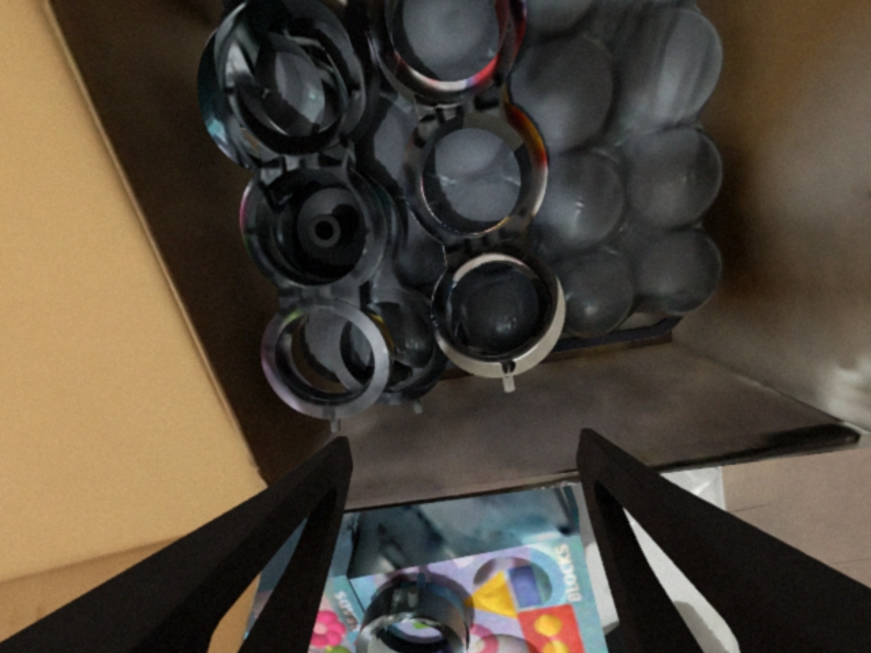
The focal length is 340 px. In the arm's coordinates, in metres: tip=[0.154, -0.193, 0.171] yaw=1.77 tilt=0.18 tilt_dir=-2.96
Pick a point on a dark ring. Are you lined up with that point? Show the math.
Dark ring: at (462, 612)
Where the gripper would land: (461, 325)
Gap right in the picture ≈ 0.000 m
Gap up in the picture ≈ -0.137 m
Picture right, in the arm's axes = (cos(yaw), sin(yaw)) = (cos(1.77), sin(1.77)) = (-0.198, 0.980)
Picture up, in the arm's axes = (-sin(yaw), cos(yaw)) = (-0.980, -0.198)
Move = gap right × picture right + gap up × picture up = 0.000 × (-0.198, 0.980) + (-0.137) × (-0.980, -0.198) = (0.134, 0.027) m
New position = tip + move = (0.154, -0.193) + (0.134, 0.027) = (0.288, -0.166) m
Length of the move = √(0.134² + 0.027²) = 0.137 m
Lined up (within 0.02 m)? 0.137 ≥ 0.02, so no
